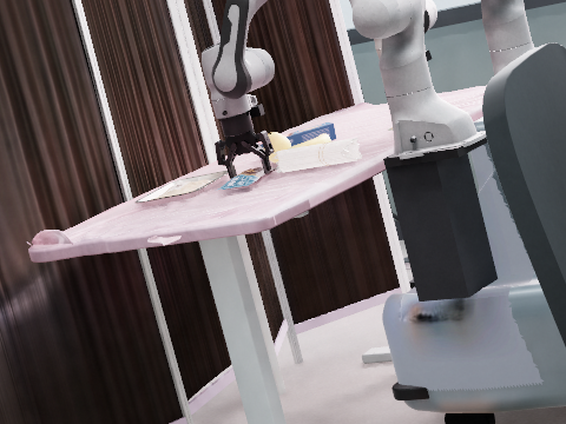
The spot at x=415, y=17 — depth? Use meters. Answer in a sentence.
Answer: The camera's distance to the spot at x=415, y=17 comes out to 4.20 metres.
Estimate how far from the lens the spot at x=109, y=264 is. Use meters. Answer in a sentence.
Answer: Looking through the camera, the spot at x=109, y=264 is about 4.71 metres away.
What's the depth to the spot at x=15, y=44? Use meters. Answer in a sentence.
Answer: Along the camera's viewing axis, the spot at x=15, y=44 is 4.56 metres out.
How far is the spot at x=172, y=57 from where the picture was taken? Use meters. Answer in a sentence.
Answer: In this image, the depth of the spot at x=172, y=57 is roughly 5.13 metres.
Tell me the distance between the camera and the spot at x=495, y=399. Use meters. Answer in a sentence.
Answer: The camera depth at the spot at x=495, y=399 is 4.26 metres.
How far away from the viewer does the spot at x=440, y=103 sit? Use meters. Answer in a sentence.
Answer: The camera depth at the spot at x=440, y=103 is 4.19 metres.
How far into the scene is the spot at x=318, y=197, counting from the camera? Use meters. Answer in a sentence.
Answer: By my estimate, the spot at x=318, y=197 is 4.15 metres from the camera.
